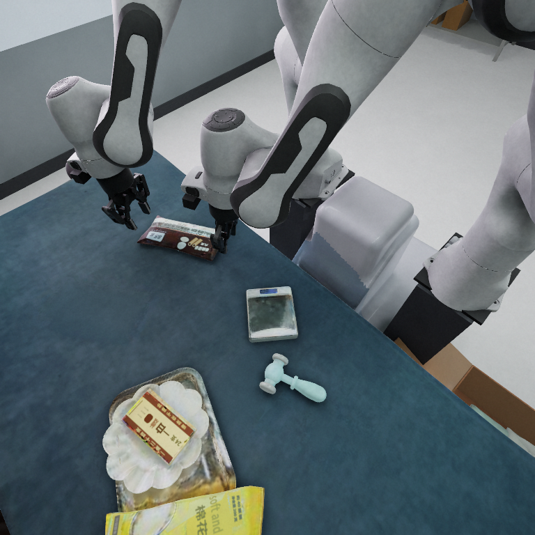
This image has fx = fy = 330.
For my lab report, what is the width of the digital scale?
10.4 centimetres.
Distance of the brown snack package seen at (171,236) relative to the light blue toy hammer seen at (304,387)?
49.3 centimetres.
